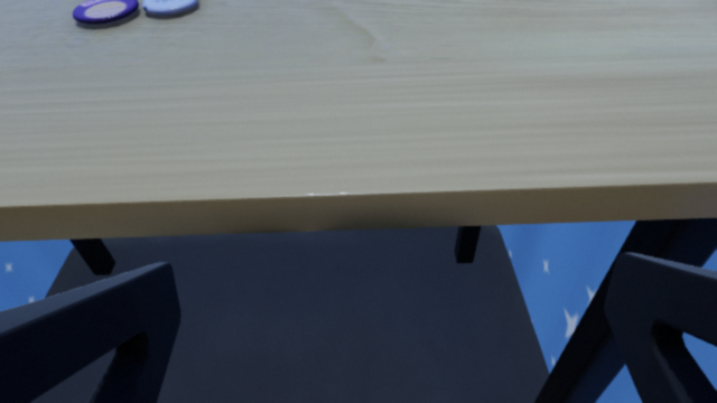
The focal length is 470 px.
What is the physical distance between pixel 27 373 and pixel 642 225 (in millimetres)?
399

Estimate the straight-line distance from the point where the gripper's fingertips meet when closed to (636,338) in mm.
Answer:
46

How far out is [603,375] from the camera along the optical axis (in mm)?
476

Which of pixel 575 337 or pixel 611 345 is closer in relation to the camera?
pixel 611 345

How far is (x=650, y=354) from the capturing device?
0.082 meters

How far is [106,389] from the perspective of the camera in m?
0.079

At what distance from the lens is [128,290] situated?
0.251 feet

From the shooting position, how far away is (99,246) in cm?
107.5

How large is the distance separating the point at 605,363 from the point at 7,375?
0.512 m

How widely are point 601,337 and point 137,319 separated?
450mm

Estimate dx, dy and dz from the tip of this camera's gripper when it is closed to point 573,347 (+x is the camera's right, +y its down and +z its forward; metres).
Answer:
(0.218, 0.136, 0.394)

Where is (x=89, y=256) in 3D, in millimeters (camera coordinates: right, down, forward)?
(-615, 127, 1070)

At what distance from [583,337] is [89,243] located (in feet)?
3.287

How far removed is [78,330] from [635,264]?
3.63 inches

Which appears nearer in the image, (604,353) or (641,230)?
(641,230)

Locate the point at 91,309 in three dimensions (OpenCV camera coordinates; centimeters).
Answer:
(-3.8, 1.5, 6.7)

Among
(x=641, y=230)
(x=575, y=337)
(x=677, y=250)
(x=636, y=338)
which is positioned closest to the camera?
(x=636, y=338)

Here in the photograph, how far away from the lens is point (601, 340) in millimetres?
432

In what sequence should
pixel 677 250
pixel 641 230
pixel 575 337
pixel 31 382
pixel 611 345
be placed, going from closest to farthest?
1. pixel 31 382
2. pixel 677 250
3. pixel 641 230
4. pixel 611 345
5. pixel 575 337

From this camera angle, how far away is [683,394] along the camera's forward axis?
0.076 meters

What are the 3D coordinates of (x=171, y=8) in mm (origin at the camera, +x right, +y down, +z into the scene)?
(-147, -152, 369)

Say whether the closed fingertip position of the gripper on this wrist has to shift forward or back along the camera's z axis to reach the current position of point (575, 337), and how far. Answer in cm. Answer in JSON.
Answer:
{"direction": "forward", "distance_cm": 38.8}

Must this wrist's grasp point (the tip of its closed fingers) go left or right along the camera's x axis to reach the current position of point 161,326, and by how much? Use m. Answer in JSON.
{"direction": "left", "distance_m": 0.044}

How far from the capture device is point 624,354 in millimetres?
90

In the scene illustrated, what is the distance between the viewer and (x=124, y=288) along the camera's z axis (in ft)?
0.248
